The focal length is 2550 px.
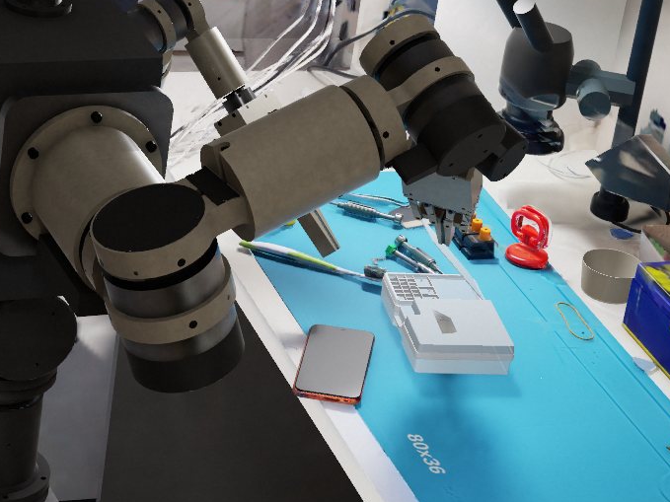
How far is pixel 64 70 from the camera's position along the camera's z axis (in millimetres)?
2494

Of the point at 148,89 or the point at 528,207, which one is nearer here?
the point at 148,89

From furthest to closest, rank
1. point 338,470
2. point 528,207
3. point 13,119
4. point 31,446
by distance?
1. point 338,470
2. point 528,207
3. point 31,446
4. point 13,119

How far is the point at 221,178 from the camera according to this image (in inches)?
90.85

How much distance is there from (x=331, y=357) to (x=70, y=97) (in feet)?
1.72

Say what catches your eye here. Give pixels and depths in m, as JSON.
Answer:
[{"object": "translucent organizer box", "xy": [472, 337], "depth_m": 2.866}, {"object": "black microscope", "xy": [549, 77], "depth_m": 3.179}]

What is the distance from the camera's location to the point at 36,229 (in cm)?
250.7

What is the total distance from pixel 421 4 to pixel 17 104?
118.6cm

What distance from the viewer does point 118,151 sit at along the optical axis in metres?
2.44

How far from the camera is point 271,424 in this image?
12.591ft

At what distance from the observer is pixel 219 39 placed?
2.89m

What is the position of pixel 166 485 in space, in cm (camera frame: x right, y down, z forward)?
(-25.3, 35.2, 382.4)

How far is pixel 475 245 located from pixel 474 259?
21mm

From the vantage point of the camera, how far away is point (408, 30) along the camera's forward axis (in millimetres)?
2367

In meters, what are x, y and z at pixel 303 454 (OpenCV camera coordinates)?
(-0.048, 0.309, 3.885)

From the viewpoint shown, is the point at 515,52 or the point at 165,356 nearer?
the point at 165,356

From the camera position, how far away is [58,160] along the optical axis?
96.29 inches

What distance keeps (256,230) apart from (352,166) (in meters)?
0.11
